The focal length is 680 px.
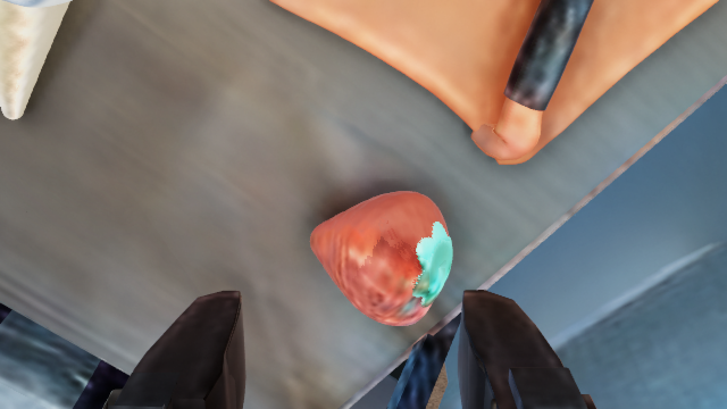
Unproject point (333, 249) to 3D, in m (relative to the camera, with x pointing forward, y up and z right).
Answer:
(0.207, -0.014, -0.009)

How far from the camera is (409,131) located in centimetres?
21.2

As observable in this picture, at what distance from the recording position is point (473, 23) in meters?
0.190

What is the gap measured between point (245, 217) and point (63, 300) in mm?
82

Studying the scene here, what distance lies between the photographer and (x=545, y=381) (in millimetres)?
128

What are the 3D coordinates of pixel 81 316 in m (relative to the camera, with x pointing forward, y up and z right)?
(0.257, -0.042, -0.107)

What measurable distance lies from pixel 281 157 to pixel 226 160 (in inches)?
0.71

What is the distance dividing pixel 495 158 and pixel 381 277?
0.051 meters

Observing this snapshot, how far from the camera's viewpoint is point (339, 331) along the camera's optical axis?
0.254m

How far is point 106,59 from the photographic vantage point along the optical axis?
0.205 m

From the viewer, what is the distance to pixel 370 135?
213mm

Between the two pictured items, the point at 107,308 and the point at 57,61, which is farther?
the point at 107,308

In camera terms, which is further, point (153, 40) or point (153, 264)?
point (153, 264)

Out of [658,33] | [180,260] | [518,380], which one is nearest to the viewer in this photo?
[518,380]

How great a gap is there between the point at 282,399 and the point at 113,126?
127 mm

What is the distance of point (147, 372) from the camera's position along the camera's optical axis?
13.3 cm

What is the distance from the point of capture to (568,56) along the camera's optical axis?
18.5 centimetres
